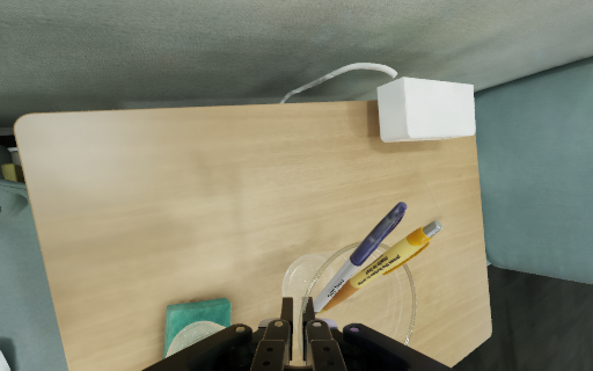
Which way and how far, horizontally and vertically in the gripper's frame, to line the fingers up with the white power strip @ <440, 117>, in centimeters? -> 18.1 cm to the right / 17.2 cm up
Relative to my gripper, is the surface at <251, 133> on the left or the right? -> Left
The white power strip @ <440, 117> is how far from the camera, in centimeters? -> 36.2 cm
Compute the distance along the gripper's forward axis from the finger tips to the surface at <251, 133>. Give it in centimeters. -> 13.3 cm
